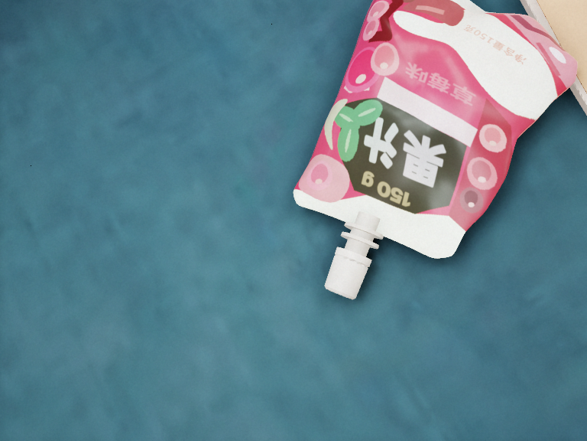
Of the spot at (148,36) and the spot at (368,357), the one farther from the camera is the spot at (148,36).
Taking depth into account, the spot at (481,295) and the spot at (304,325) are 7.6 centimeters apart.
Taking depth into account, the spot at (89,223) and the spot at (515,382) are 20.2 centimeters apart.
From the spot at (368,357) to the spot at (269,433) it is 5.3 centimeters.
Seen from the camera, the spot at (89,223) lies at a depth of 37.4 centimeters.
The camera sees the spot at (515,382) at a depth of 32.6 centimeters.
The camera's distance to the spot at (269,433) comes out to 33.9 centimeters.
